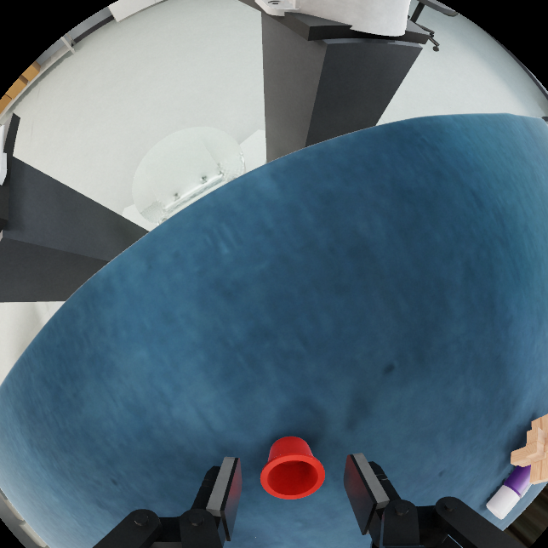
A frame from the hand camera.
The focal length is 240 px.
Question: How far in the gripper's pointing direction does the surface at (165, 323) lie beyond the fingertips (centimeters)? A rough figure will do. Reply in plain English.
Answer: Approx. 3 cm.

Question: Can you confirm the jaws are lined up with the surface at (165, 323) to within 4 cm?
Answer: No

Question: Can you tell which is nearer the fingertips, the surface at (343, 204) or the small red cup at (306, 474)? Reply in plain English.
Answer: I'd say the small red cup at (306, 474).

Question: how to center the jaws on the surface at (319, 338)? left or right, up or down, how much
(Unit: centimeters) A rough figure will do. Reply in plain English.
Answer: 1 cm right and 6 cm up should do it.

Question: how far ahead of the gripper tips is the surface at (319, 338) along its axis
(Unit: centimeters) A rough figure will do. Reply in plain English.
Answer: About 3 cm, forward only.

